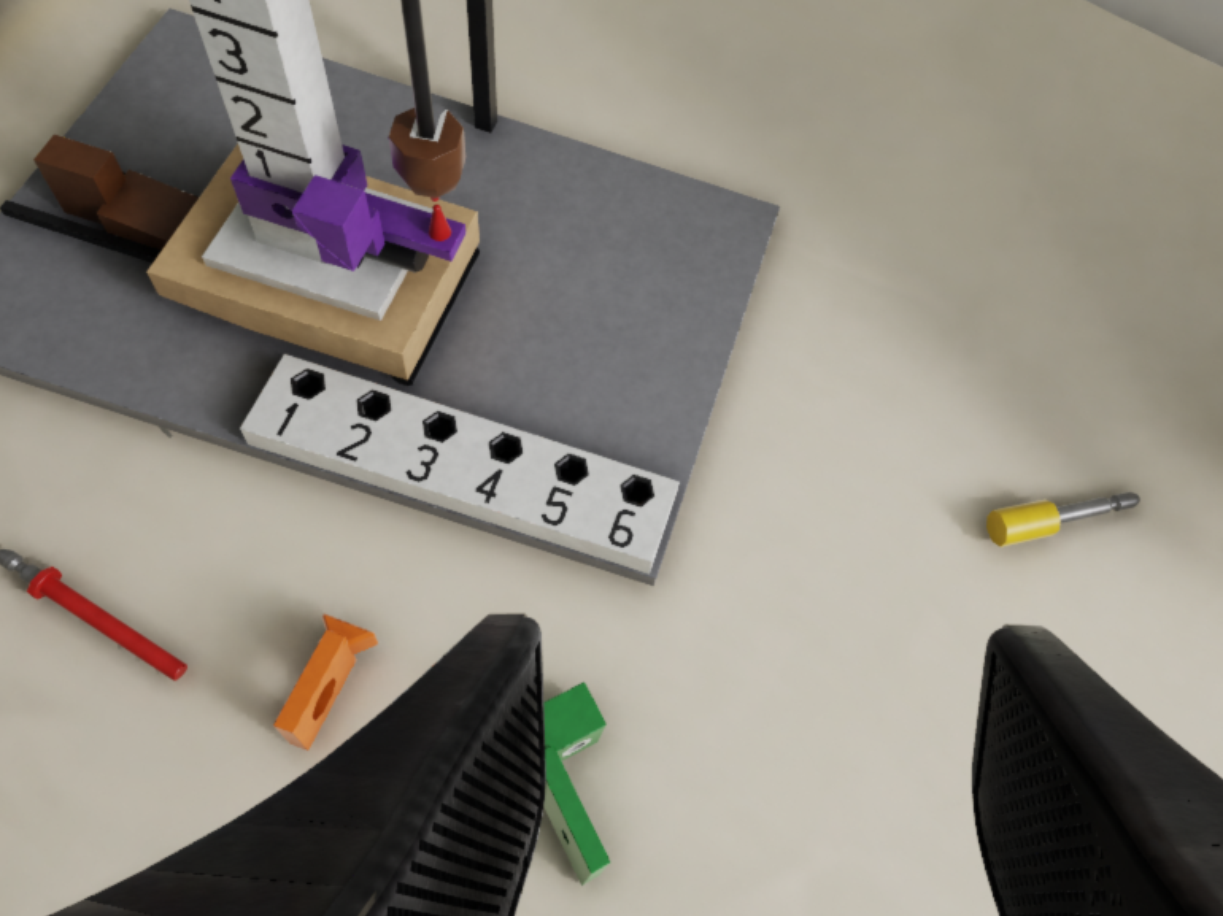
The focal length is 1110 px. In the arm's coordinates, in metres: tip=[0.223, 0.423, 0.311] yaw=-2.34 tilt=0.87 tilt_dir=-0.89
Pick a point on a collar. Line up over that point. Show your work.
Collar: pixel (339, 203)
Where the gripper would land: (610, 906)
Error right in the picture ≈ -0.112 m
Error up in the picture ≈ 0.198 m
Picture right, in the arm's axes = (cos(yaw), sin(yaw)) = (cos(-2.34), sin(-2.34)) = (-0.696, -0.718)
Picture up, in the arm's axes = (-sin(yaw), cos(yaw)) = (0.718, -0.696)
Move = error right · picture right + error up · picture up = -0.112 · (-0.696, -0.718) + 0.198 · (0.718, -0.696) = (0.220, -0.057) m
Target = tip + move = (0.223, 0.423) + (0.220, -0.057) = (0.443, 0.366) m
Length of the move = √(0.220² + (-0.057)²) = 0.227 m
Lined up before the move (within 0.02 m)? 0.227 ≥ 0.02, so no
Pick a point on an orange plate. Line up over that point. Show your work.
Orange plate: pixel (313, 697)
Where the gripper would land: (610, 906)
Error right in the picture ≈ -0.102 m
Error up in the picture ≈ 0.055 m
Picture right, in the arm's axes = (cos(yaw), sin(yaw)) = (cos(-2.34), sin(-2.34)) = (-0.696, -0.718)
Picture up, in the arm's axes = (-sin(yaw), cos(yaw)) = (0.718, -0.696)
Move = error right · picture right + error up · picture up = -0.102 · (-0.696, -0.718) + 0.055 · (0.718, -0.696) = (0.110, 0.035) m
Target = tip + move = (0.223, 0.423) + (0.110, 0.035) = (0.333, 0.458) m
Length of the move = √(0.110² + 0.035²) = 0.115 m
Lined up before the move (within 0.02 m)? 0.115 ≥ 0.02, so no
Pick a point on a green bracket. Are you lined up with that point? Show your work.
Green bracket: pixel (570, 731)
Where the gripper would land: (610, 906)
Error right in the picture ≈ -0.018 m
Error up in the picture ≈ 0.051 m
Picture right, in the arm's axes = (cos(yaw), sin(yaw)) = (cos(-2.34), sin(-2.34)) = (-0.696, -0.718)
Picture up, in the arm's axes = (-sin(yaw), cos(yaw)) = (0.718, -0.696)
Move = error right · picture right + error up · picture up = -0.018 · (-0.696, -0.718) + 0.051 · (0.718, -0.696) = (0.049, -0.023) m
Target = tip + move = (0.223, 0.423) + (0.049, -0.023) = (0.272, 0.400) m
Length of the move = √(0.049² + (-0.023)²) = 0.054 m
Lined up (within 0.02 m)? 0.054 ≥ 0.02, so no
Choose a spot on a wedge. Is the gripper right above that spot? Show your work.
Wedge: pixel (138, 215)
Where the gripper would land: (610, 906)
Error right in the picture ≈ -0.208 m
Error up in the picture ≈ 0.237 m
Picture right, in the arm's axes = (cos(yaw), sin(yaw)) = (cos(-2.34), sin(-2.34)) = (-0.696, -0.718)
Picture up, in the arm's axes = (-sin(yaw), cos(yaw)) = (0.718, -0.696)
Move = error right · picture right + error up · picture up = -0.208 · (-0.696, -0.718) + 0.237 · (0.718, -0.696) = (0.315, -0.016) m
Target = tip + move = (0.223, 0.423) + (0.315, -0.016) = (0.538, 0.407) m
Length of the move = √(0.315² + (-0.016)²) = 0.315 m
Lined up (within 0.02 m)? 0.315 ≥ 0.02, so no
